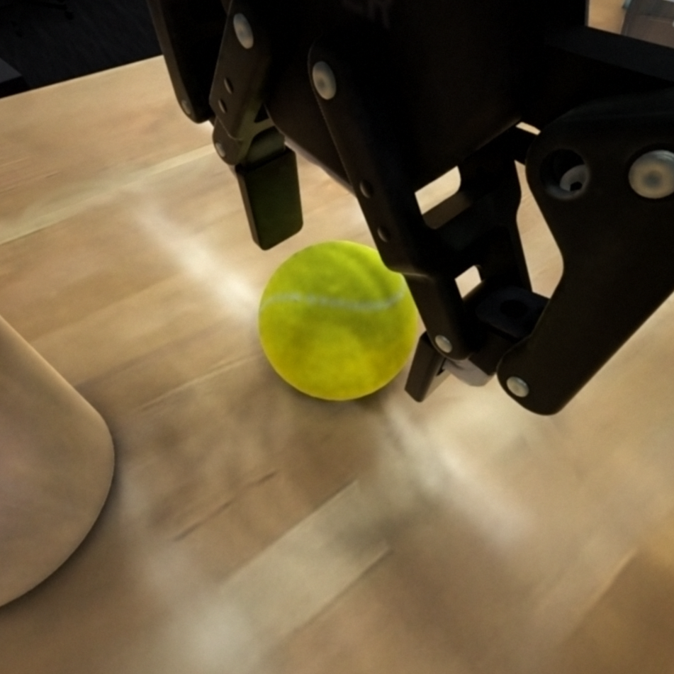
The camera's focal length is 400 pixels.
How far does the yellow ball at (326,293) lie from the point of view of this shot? The depth is 13.4 cm.
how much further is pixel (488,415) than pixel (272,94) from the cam Just about 7.9 cm.
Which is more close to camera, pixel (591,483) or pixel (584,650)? Pixel (584,650) is closest.
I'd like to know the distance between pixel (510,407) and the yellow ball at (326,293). The distance is about 10.0 cm.
